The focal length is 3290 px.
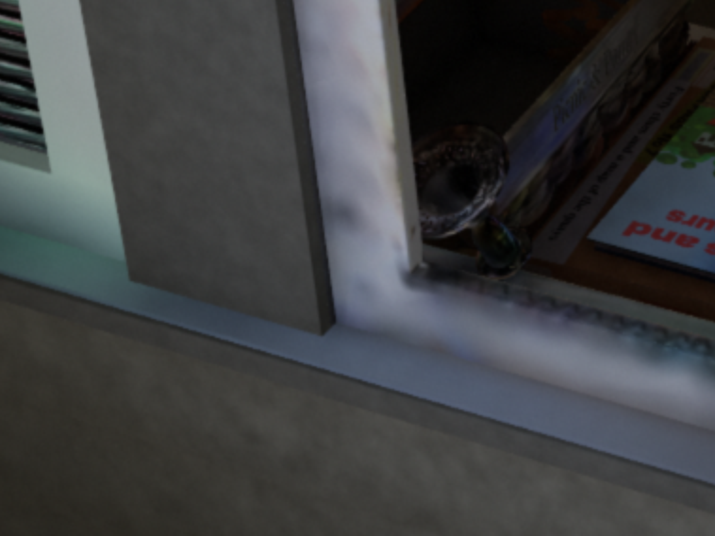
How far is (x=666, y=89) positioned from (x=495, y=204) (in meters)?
0.224

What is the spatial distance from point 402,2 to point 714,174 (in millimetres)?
299

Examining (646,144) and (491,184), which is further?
(646,144)

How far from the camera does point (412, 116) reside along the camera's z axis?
2.485 metres

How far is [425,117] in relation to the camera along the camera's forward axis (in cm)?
248.1

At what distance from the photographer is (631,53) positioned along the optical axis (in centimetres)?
236.8

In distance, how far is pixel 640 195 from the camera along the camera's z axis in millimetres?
2280

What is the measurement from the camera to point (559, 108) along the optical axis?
7.512ft

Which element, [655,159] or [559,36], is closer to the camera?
[655,159]

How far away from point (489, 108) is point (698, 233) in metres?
0.295

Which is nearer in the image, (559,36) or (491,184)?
(491,184)

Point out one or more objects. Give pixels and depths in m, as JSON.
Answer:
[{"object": "metal ornament", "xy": [453, 189], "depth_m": 2.179}]

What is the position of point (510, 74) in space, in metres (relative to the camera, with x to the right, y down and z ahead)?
(0.117, -0.148, 2.518)

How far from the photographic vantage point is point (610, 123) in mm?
2377

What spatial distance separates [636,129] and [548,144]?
0.103 m

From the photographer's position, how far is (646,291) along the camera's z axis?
2.214 metres

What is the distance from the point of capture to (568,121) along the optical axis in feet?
7.566

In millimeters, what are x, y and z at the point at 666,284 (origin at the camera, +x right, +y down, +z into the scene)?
(208, 11, 2211)
